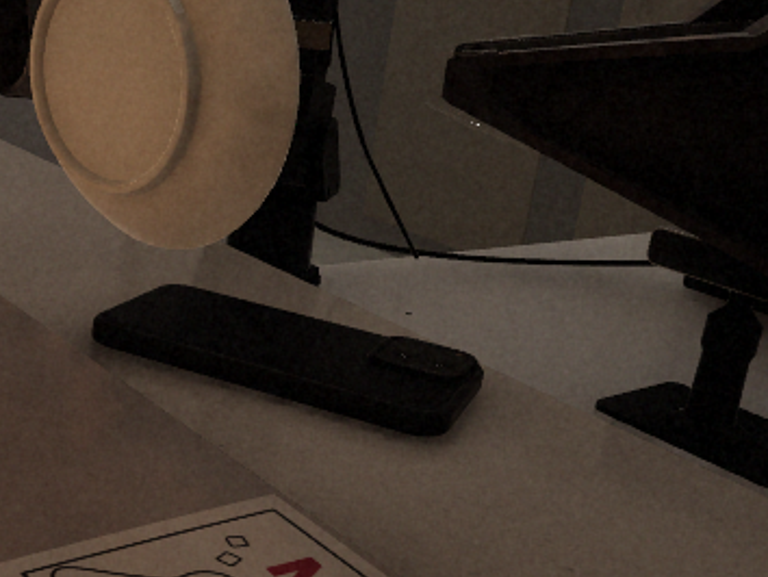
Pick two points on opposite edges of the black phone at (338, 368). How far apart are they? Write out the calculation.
Real size: about 16.4 cm
Edge pixels: (106, 310), (470, 401)
Size in the image = sqrt((470 - 106)^2 + (401 - 310)^2) = 375 px
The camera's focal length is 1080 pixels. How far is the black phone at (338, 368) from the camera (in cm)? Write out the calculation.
Distance = focal length * real size / size in the image = 1080 * 16.4 / 375 = 47.2 cm
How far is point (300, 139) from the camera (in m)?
0.682
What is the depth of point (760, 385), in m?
0.686
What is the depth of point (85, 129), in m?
0.302
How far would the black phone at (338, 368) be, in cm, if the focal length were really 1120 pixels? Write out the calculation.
Distance = focal length * real size / size in the image = 1120 * 16.4 / 375 = 49.0 cm
